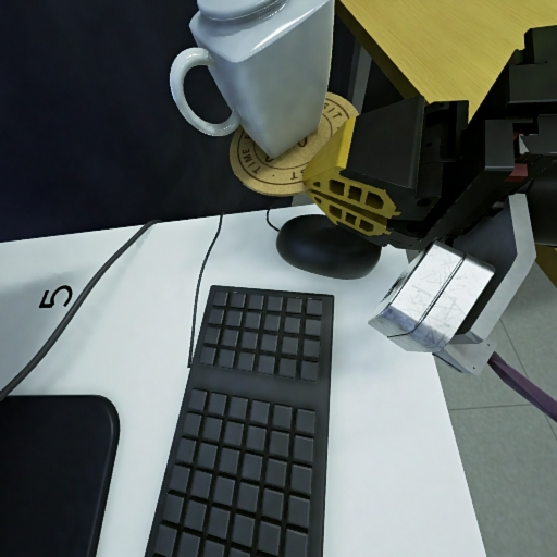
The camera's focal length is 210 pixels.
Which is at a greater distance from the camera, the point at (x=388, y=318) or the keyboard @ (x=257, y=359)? The keyboard @ (x=257, y=359)
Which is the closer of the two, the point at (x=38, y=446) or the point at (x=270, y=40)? The point at (x=270, y=40)
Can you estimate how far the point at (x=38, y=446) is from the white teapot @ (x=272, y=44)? 15 inches
